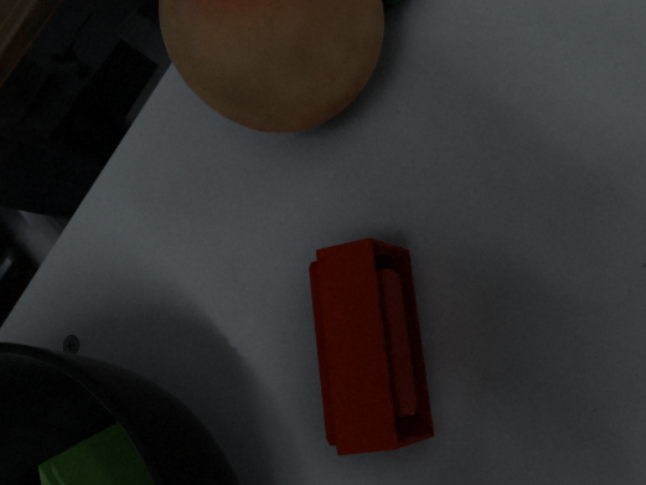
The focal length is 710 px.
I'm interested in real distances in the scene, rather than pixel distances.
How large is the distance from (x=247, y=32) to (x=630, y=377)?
15.3cm

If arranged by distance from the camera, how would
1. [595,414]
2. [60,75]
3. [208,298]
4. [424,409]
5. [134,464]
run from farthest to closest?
[60,75]
[208,298]
[134,464]
[424,409]
[595,414]

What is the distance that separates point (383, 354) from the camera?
213mm

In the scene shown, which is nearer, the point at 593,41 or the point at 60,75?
the point at 593,41

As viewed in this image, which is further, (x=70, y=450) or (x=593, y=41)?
(x=70, y=450)

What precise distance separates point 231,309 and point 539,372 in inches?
4.76

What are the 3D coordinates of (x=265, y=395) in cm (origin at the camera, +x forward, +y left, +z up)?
(26.8, 2.0, -5.6)

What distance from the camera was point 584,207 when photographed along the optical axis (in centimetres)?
21.9

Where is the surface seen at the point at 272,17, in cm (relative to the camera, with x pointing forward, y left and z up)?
(20.8, 1.4, 6.6)

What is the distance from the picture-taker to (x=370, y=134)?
0.261 meters

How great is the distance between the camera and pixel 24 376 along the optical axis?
279 millimetres

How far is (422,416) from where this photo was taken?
235 mm

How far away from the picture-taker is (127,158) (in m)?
0.318

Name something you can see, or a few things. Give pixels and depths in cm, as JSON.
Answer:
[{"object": "red building block", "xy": [362, 323], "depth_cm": 21.7}]

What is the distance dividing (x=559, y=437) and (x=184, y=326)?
5.92 inches

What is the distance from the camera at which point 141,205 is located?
0.310m

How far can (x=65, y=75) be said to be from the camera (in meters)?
1.340

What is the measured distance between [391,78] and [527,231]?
7.8cm
